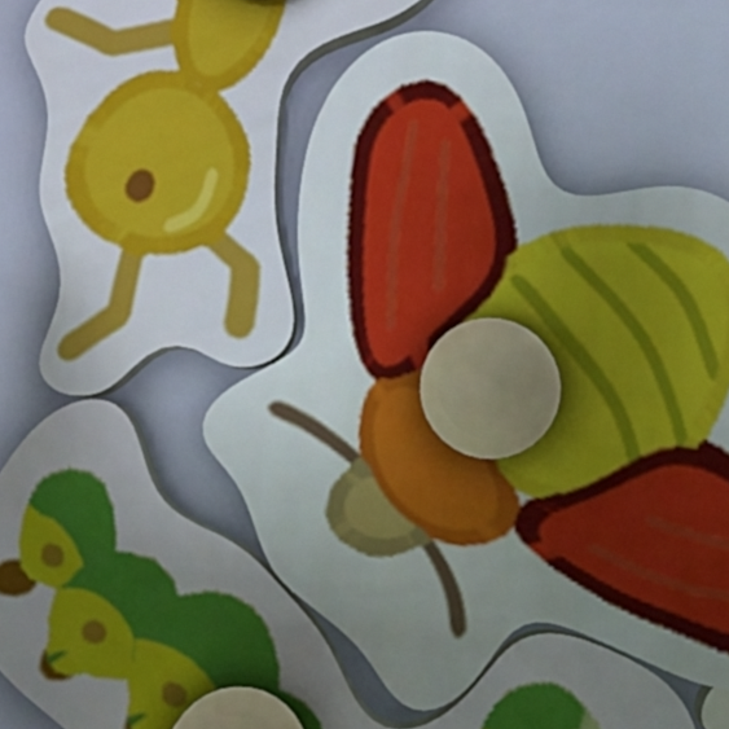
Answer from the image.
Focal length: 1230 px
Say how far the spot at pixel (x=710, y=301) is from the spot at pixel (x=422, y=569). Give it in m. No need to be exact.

0.04

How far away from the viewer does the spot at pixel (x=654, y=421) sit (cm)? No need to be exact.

12

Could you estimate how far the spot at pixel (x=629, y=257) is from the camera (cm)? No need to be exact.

12

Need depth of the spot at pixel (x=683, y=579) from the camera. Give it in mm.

115

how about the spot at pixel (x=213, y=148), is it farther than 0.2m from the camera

no

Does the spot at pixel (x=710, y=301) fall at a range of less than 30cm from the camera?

yes

